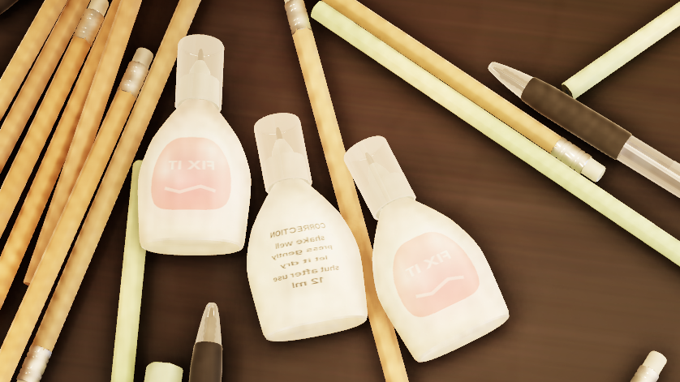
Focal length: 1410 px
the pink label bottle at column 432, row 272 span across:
0.038 meters
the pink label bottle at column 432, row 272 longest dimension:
0.055 meters
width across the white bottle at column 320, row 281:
0.038 meters
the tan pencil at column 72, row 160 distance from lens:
0.492 meters
